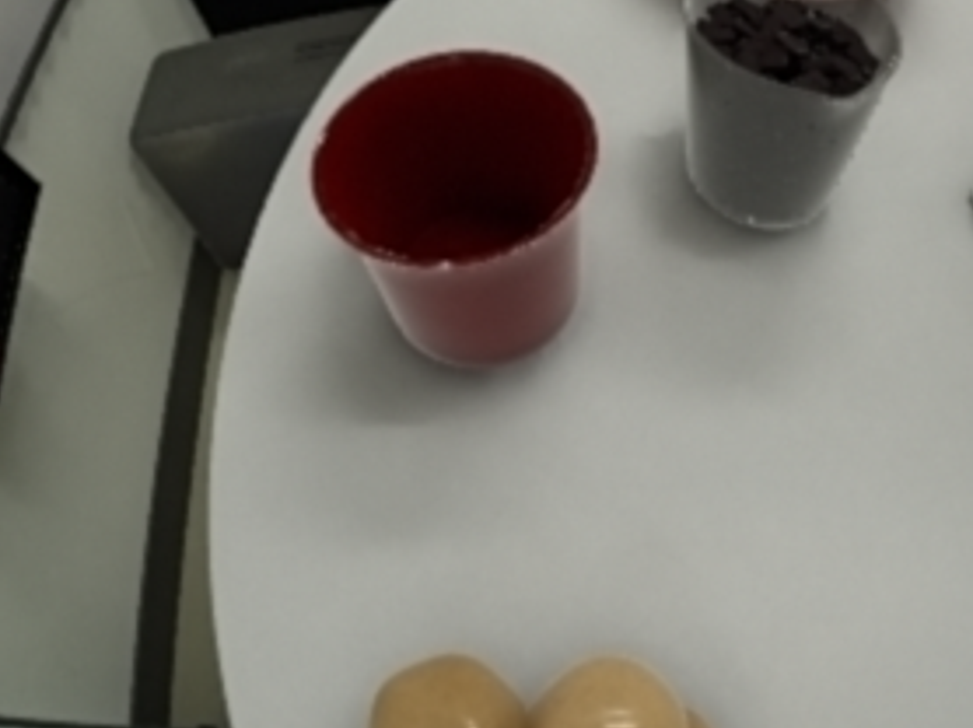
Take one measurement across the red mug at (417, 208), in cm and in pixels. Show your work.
Actual size ≈ 8.0 cm
Edge pixels: (318, 208), (581, 208)
Apparent size = 581 - 318 = 263 px
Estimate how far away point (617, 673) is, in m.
0.209
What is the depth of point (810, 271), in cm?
28.5
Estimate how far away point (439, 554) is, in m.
0.278
